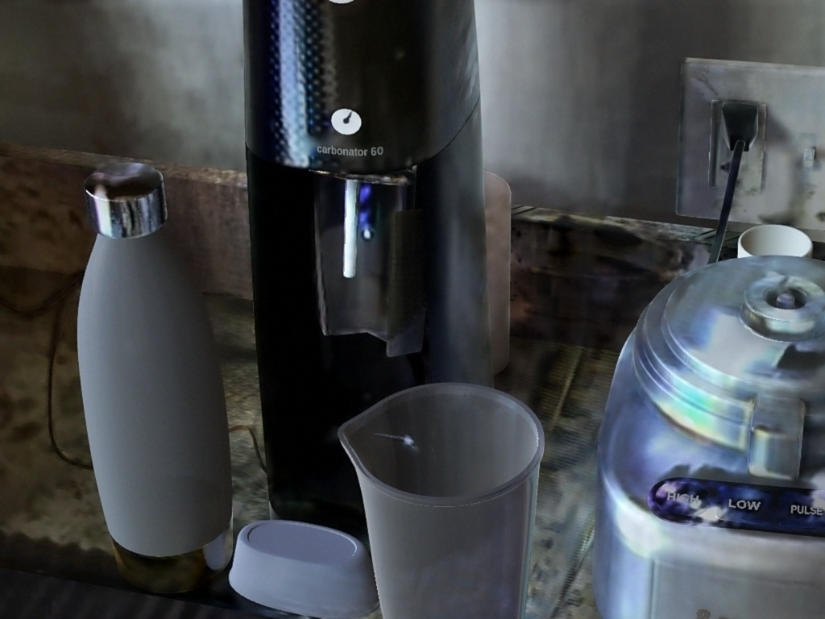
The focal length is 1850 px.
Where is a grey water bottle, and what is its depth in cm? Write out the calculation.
Position in the image: (157, 355)
Opposite edges: (81, 387), (220, 368)
Span in the image = √((220 - 81)² + (387 - 368)²) = 140 px
True span ≈ 8.2 cm
Distance = focal length · true span / span in the image = 1850 · 8.2 / 140 = 108.4 cm
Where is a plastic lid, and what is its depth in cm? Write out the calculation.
Position in the image: (307, 558)
Opposite edges: (299, 614), (317, 525)
Span in the image = √((317 - 299)² + (614 - 525)²) = 91 px
True span ≈ 5.5 cm
Distance = focal length · true span / span in the image = 1850 · 5.5 / 91 = 111.8 cm
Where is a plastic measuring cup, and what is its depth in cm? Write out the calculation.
Position in the image: (434, 558)
Opposite edges: (363, 500), (536, 500)
Span in the image = 536 - 363 = 173 px
True span ≈ 9.1 cm
Distance = focal length · true span / span in the image = 1850 · 9.1 / 173 = 97.3 cm
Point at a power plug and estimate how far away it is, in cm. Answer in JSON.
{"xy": [745, 129], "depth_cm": 121.2}
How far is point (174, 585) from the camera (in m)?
1.15
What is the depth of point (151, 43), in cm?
135.9
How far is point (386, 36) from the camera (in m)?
0.98
